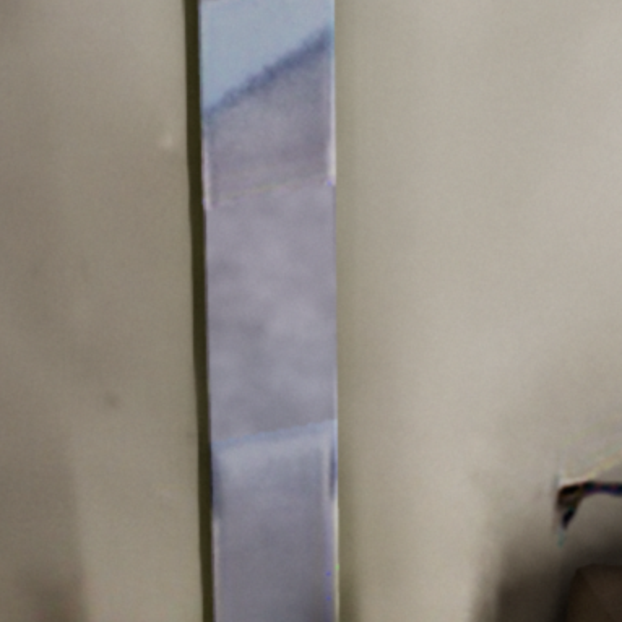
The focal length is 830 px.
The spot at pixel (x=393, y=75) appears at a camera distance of 10 cm.
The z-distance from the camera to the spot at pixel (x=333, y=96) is 9 cm.
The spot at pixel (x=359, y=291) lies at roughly 10 cm from the camera.
